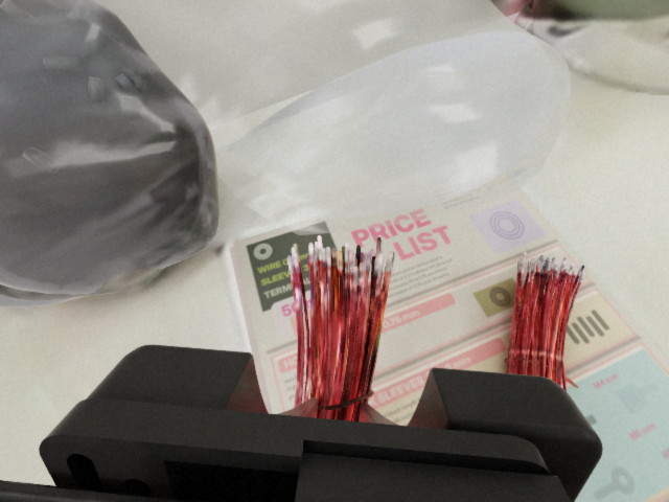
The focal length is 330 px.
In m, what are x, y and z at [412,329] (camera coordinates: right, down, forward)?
(0.061, 0.062, 0.259)

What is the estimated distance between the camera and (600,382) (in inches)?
9.46

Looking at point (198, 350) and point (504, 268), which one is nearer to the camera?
point (198, 350)

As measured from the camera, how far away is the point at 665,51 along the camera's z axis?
37.8 centimetres

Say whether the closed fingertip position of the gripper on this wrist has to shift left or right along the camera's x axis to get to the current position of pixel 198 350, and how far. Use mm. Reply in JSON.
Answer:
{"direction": "left", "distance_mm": 22}

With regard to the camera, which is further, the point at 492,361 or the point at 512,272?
the point at 512,272

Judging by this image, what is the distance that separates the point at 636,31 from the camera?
0.377 metres

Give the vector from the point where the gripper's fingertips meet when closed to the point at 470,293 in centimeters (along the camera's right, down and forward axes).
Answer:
(11.3, -3.7, 12.2)

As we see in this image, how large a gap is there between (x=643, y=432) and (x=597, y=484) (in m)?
0.052

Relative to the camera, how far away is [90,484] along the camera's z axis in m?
0.044

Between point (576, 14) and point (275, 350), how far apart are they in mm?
528

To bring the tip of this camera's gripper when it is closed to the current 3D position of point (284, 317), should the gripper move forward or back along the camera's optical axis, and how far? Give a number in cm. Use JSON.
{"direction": "forward", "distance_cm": 11.0}

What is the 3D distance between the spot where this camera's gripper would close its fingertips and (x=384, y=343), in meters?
0.107

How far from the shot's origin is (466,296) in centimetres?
27.4

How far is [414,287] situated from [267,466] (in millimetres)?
251

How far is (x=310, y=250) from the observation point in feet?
0.522

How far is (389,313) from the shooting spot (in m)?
0.266

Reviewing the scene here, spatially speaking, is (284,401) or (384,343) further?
(384,343)

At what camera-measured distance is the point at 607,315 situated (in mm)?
267

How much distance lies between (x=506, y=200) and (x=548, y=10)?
319 mm

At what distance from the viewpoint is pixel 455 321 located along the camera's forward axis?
26.3cm

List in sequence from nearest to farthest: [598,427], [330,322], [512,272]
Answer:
1. [330,322]
2. [598,427]
3. [512,272]

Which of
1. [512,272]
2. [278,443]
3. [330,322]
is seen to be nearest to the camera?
[278,443]

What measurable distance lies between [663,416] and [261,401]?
1.006 feet

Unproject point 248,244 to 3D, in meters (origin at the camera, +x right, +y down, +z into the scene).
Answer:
(-0.078, -0.006, 0.298)

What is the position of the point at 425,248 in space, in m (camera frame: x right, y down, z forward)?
(0.082, -0.002, 0.297)
